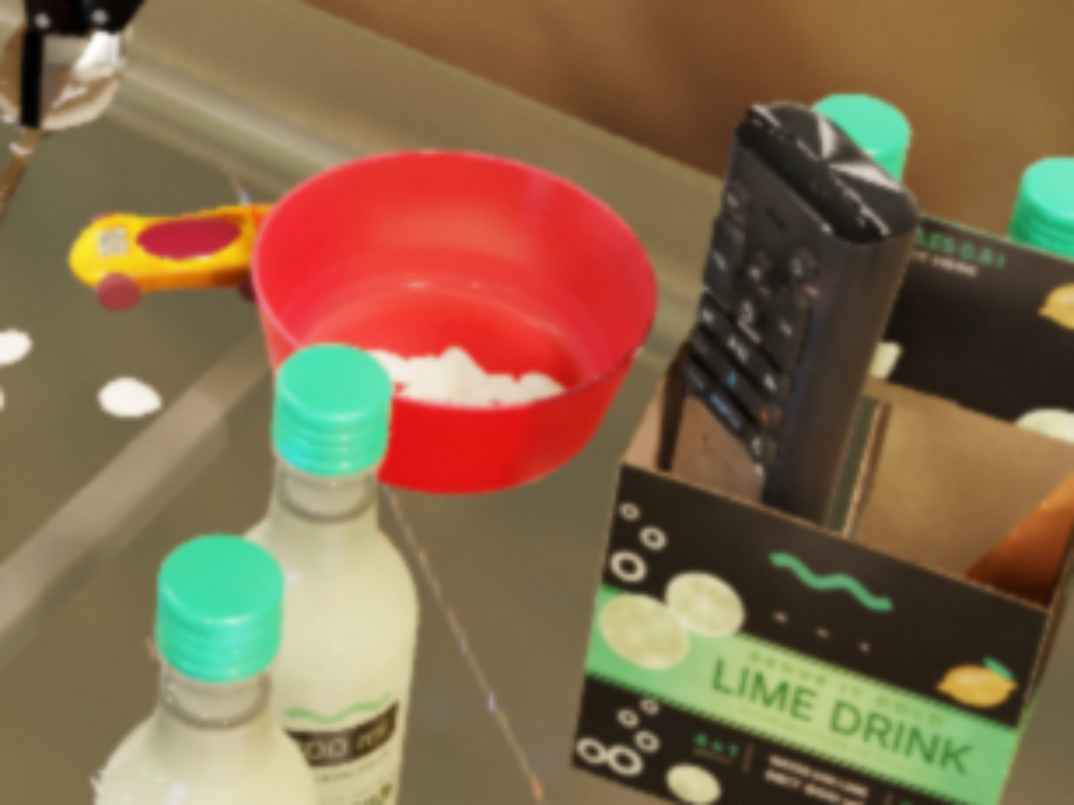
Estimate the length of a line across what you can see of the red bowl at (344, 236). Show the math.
True size: about 12.0 cm
Edge pixels: (320, 172), (589, 440)
Size in pixels = sqrt((589 - 320)^2 + (440 - 172)^2) = 380 px
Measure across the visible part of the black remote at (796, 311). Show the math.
True size: about 4.6 cm
Edge pixels: (703, 283), (881, 338)
Size in pixels = sqrt((881 - 703)^2 + (338 - 283)^2) = 186 px
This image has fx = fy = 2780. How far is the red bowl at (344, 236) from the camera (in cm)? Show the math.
Distance from the camera = focal length * true size / size in pixels = 2780 * 12.0 / 380 = 87.8 cm
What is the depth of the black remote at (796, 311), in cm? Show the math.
Distance from the camera = focal length * true size / size in pixels = 2780 * 4.6 / 186 = 68.8 cm
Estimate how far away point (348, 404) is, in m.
0.596
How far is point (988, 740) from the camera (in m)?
0.671
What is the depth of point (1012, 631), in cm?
64.7
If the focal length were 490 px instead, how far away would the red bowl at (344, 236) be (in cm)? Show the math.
Distance from the camera = focal length * true size / size in pixels = 490 * 12.0 / 380 = 15.5 cm
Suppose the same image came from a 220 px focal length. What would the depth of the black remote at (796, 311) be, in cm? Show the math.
Distance from the camera = focal length * true size / size in pixels = 220 * 4.6 / 186 = 5.4 cm
